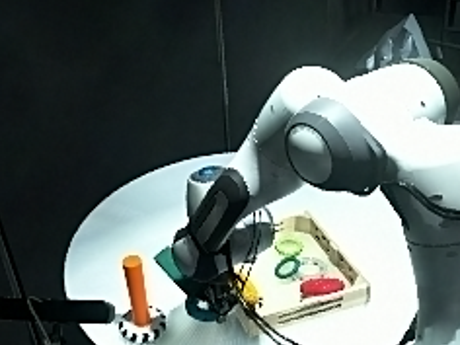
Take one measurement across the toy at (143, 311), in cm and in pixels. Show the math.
Actual size ~ 15.9 cm
Endpoints: (143, 270), (143, 343)
Size in pixels = 343 - 270 = 73 px
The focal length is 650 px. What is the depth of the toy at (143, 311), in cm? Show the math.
Depth = focal length * actual size / size in pixels = 650 * 15.9 / 73 = 141.6 cm
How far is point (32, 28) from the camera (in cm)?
201.4
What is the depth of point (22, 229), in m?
2.230
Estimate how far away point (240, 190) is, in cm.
90.6
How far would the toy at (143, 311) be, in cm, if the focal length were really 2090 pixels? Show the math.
Depth = focal length * actual size / size in pixels = 2090 * 15.9 / 73 = 455.2 cm
